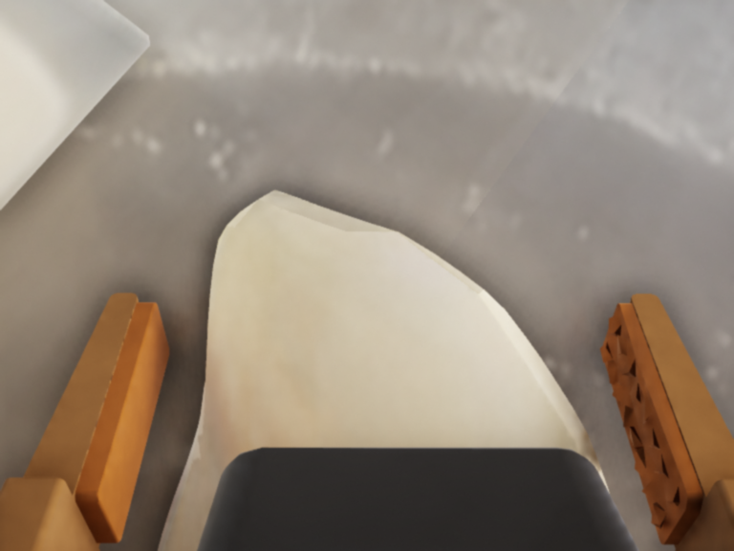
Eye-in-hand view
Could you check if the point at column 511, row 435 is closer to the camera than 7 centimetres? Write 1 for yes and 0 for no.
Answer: 0
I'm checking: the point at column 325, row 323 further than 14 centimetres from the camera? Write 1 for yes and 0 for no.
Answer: 0
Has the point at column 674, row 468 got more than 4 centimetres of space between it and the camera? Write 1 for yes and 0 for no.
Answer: 1
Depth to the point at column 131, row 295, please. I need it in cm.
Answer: 11.7 centimetres.
